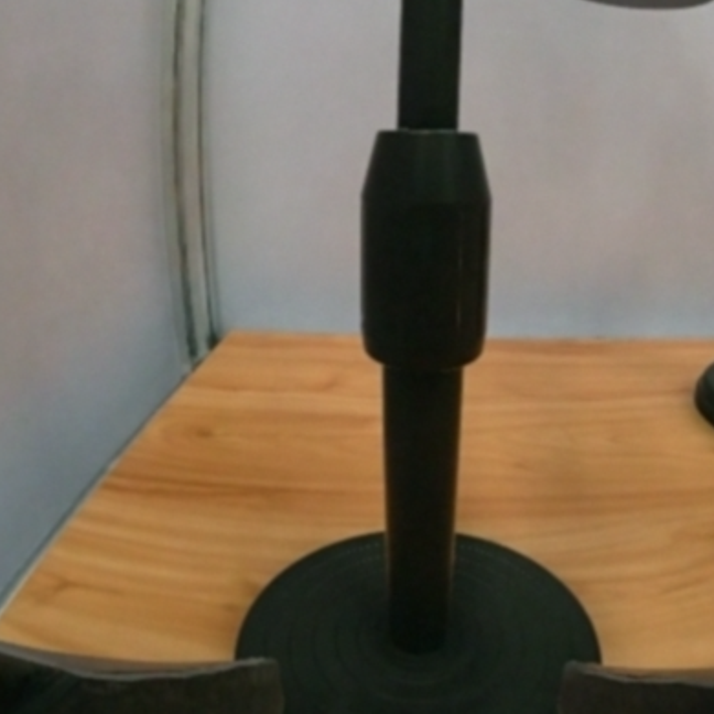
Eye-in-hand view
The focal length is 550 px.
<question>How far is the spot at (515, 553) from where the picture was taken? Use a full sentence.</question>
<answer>The range from the camera to the spot at (515, 553) is 0.175 m.</answer>
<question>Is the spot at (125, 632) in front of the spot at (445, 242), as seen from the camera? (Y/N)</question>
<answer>N</answer>
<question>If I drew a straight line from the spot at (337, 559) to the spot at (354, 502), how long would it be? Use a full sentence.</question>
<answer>The distance of the spot at (337, 559) from the spot at (354, 502) is about 0.057 m.</answer>
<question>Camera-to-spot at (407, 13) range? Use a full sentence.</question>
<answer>Seen from the camera, the spot at (407, 13) lies at a depth of 0.080 m.</answer>
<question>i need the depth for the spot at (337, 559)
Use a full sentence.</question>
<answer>The image puts the spot at (337, 559) at a depth of 0.177 m.</answer>
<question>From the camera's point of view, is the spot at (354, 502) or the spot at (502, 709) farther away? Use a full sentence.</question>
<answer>Of the spot at (502, 709) and the spot at (354, 502), the more remote from the camera is the spot at (354, 502).</answer>
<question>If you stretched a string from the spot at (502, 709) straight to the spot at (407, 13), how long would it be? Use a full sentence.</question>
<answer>The spot at (407, 13) lies at a distance from the spot at (502, 709) of about 0.158 m.</answer>
